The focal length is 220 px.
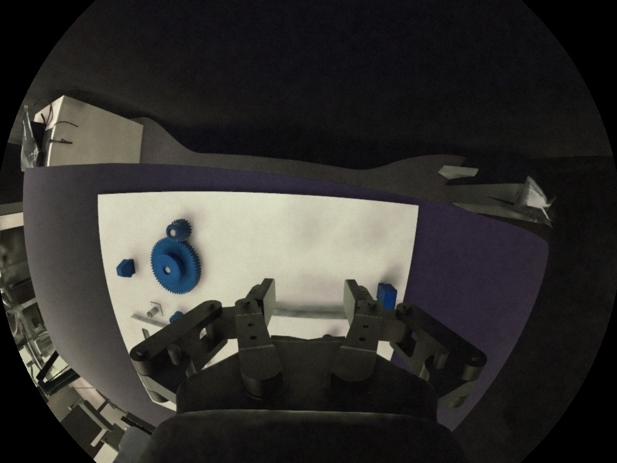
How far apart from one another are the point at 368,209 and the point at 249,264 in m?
0.121

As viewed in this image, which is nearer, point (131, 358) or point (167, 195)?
point (131, 358)

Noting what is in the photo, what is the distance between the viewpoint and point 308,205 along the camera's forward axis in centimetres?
18.9

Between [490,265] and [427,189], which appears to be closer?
[490,265]

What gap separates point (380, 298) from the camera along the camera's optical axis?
185 millimetres

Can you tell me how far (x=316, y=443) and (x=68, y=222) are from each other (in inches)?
17.44

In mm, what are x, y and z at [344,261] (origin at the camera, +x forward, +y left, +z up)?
(197, -33, -28)

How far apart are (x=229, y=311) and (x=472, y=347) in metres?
0.117

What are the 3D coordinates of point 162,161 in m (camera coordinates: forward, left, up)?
(0.994, 0.833, 0.399)

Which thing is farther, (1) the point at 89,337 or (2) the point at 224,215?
(1) the point at 89,337

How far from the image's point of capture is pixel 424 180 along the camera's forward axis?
3.308ft

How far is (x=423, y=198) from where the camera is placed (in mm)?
1023

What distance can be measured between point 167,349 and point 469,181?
1186 mm

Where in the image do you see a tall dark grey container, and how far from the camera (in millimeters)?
(529, 205), 487 millimeters

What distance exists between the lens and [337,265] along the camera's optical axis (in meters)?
0.198

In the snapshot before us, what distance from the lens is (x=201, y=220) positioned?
7.54 inches

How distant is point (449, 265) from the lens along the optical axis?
0.205 m

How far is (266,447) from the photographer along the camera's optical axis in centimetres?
1.6
